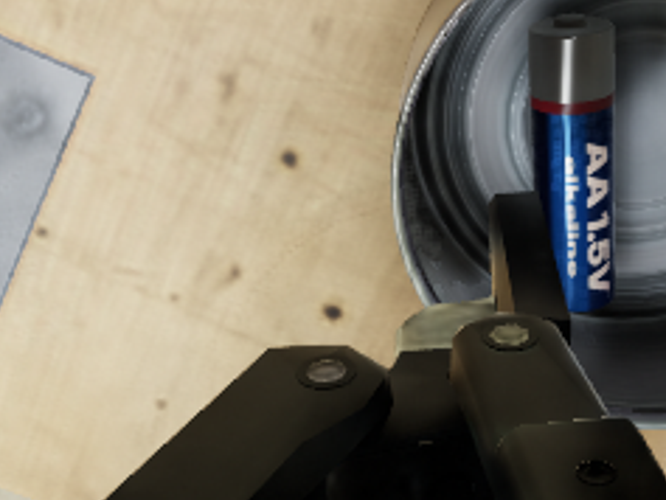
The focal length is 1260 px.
**Question:** camera to the point at <108, 380> distance pls
No need to be exact.
**Answer:** Around 0.25 m

**Question:** Find the distance between the battery located at <557, 158> and the camera. No need to be exact.
**Answer:** Around 0.21 m

**Question:** What is the distance between the camera and the point at <372, 91>? No need to be exact.
**Answer:** Around 0.22 m

